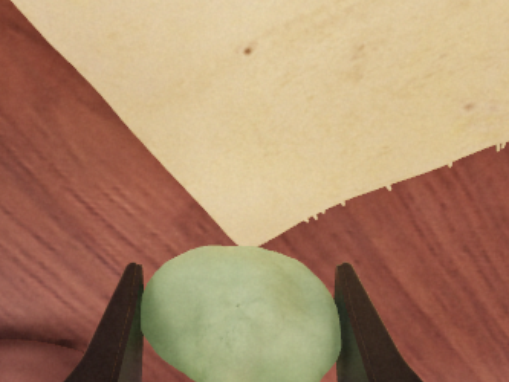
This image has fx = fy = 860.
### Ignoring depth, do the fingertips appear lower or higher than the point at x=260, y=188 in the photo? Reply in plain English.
In the photo, the fingertips appear lower than the point at x=260, y=188.

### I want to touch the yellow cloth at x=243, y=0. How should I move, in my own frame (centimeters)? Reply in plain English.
Move 0.1 cm to the right, 5.1 cm up and 2.6 cm forward.

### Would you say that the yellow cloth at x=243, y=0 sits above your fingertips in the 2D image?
Yes.

